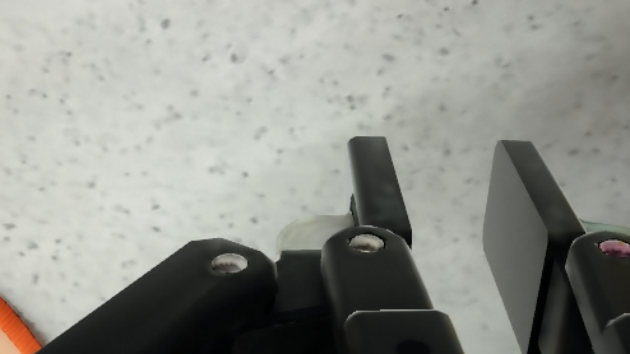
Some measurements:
Prompt: how far away is the spot at pixel [358, 287] from the camera in this shot
A: 8.1 cm
B: 11.8 cm
C: 5.6 cm
Response: B: 11.8 cm

Prompt: Which of the spot at pixel [230, 283] or the spot at pixel [624, 97] is the shorter distance from the camera?
A: the spot at pixel [624, 97]
B: the spot at pixel [230, 283]
Response: B: the spot at pixel [230, 283]

Prompt: Please identify which of the spot at pixel [245, 336] and the spot at pixel [454, 17] is nearest the camera.
A: the spot at pixel [454, 17]
B: the spot at pixel [245, 336]
Response: B: the spot at pixel [245, 336]

Prompt: how far away is the spot at pixel [621, 63] from the camera in this shot
A: 48.0 cm
B: 191.1 cm
C: 24.1 cm
D: 95.8 cm
Response: C: 24.1 cm

